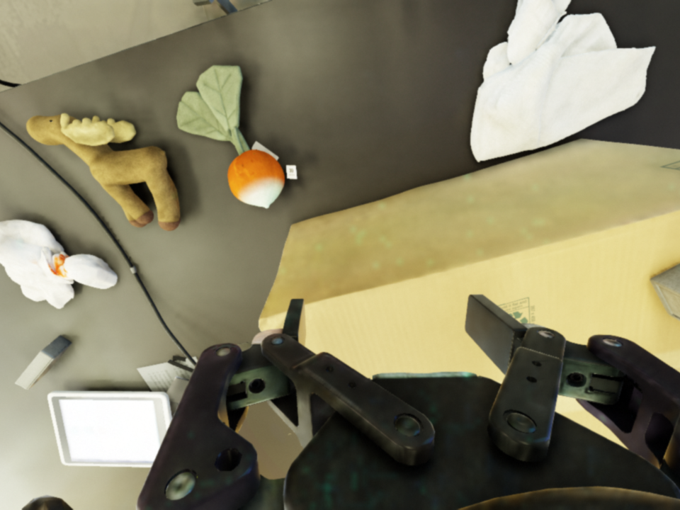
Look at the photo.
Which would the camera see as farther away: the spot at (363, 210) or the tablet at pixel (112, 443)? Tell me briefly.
The tablet at pixel (112, 443), by depth.

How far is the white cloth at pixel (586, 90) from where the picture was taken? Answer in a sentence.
The depth is 43.0 cm.

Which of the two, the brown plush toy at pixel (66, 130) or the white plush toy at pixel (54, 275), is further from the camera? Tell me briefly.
The white plush toy, by depth.

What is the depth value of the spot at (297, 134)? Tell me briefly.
Estimated at 46.1 cm.

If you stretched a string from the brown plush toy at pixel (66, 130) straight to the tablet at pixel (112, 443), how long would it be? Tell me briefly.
Estimated: 66.4 cm.

